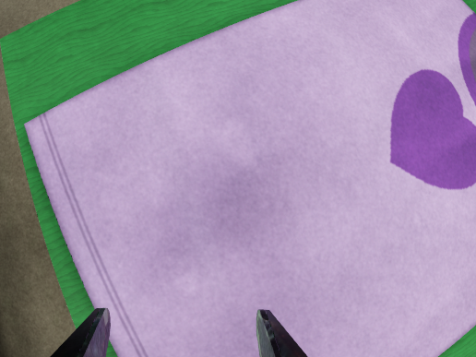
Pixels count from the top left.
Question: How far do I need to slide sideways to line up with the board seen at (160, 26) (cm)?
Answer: Just about 2.4 cm to the left.

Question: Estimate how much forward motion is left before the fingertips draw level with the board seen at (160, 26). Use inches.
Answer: That'd be 8.9 in.

